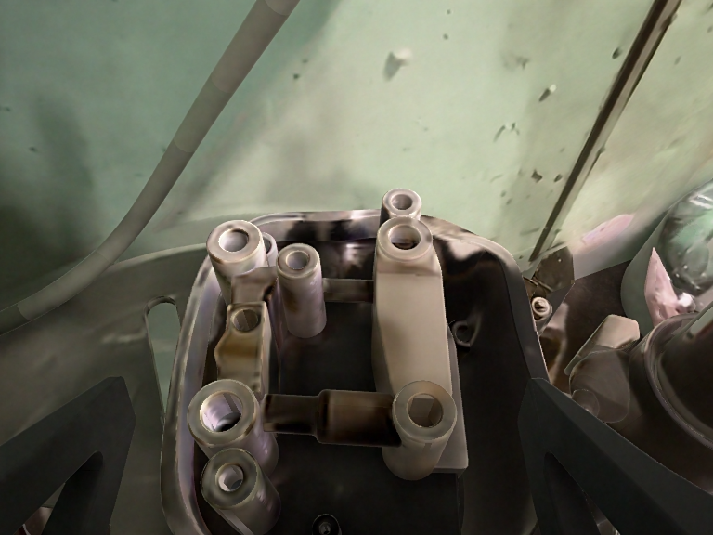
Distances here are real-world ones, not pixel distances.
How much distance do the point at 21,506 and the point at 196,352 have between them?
0.279ft

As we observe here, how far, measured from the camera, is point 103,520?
0.10 m

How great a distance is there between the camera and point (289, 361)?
164mm

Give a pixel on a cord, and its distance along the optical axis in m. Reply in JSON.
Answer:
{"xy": [215, 89], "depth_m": 0.160}

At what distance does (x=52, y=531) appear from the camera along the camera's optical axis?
90 millimetres

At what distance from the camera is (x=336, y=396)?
0.12 m

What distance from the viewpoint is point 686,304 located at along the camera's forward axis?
27.86 inches

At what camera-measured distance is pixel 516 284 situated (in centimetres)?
16.9

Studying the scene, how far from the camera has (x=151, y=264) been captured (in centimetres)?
25.1

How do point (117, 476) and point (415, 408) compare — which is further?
point (415, 408)

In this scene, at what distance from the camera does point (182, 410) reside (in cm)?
14.2

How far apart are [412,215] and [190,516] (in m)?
0.10

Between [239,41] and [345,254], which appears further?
[345,254]

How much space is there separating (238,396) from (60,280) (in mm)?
129

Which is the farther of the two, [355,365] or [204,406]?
[355,365]

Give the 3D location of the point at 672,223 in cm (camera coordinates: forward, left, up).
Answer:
(78.8, -49.1, 6.9)

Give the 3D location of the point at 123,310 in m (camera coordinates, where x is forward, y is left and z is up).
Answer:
(0.235, 0.108, -0.020)

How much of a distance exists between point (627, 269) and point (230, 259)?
920 mm
